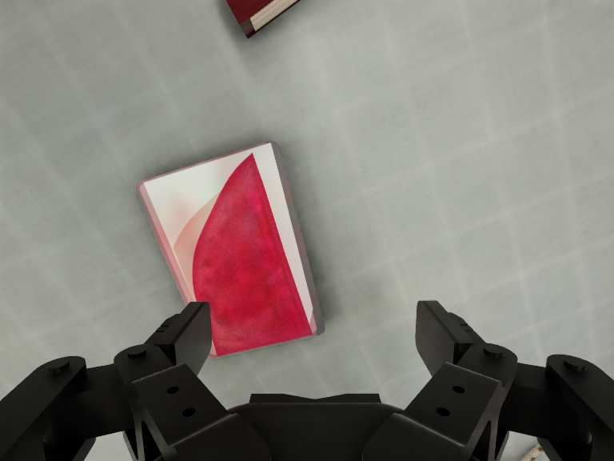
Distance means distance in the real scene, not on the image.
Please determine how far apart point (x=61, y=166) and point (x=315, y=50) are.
approx. 152 mm
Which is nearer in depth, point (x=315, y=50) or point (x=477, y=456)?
point (x=477, y=456)
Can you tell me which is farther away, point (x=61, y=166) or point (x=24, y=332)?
point (x=24, y=332)
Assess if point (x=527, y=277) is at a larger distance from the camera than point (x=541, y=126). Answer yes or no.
yes
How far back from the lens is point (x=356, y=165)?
approx. 202 mm
